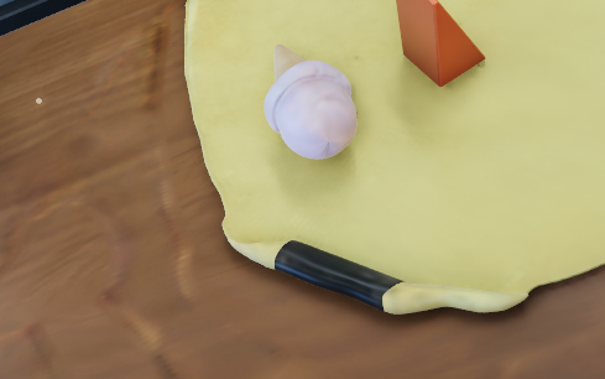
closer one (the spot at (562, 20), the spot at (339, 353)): spot at (339, 353)
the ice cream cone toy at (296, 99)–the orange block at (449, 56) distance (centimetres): 7.6
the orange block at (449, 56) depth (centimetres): 32.0
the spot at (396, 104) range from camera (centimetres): 33.7
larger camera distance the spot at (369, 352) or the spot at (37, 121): spot at (37, 121)
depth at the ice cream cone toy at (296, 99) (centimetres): 29.9
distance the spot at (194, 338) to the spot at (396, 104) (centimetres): 14.6
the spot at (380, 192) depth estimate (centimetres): 31.5
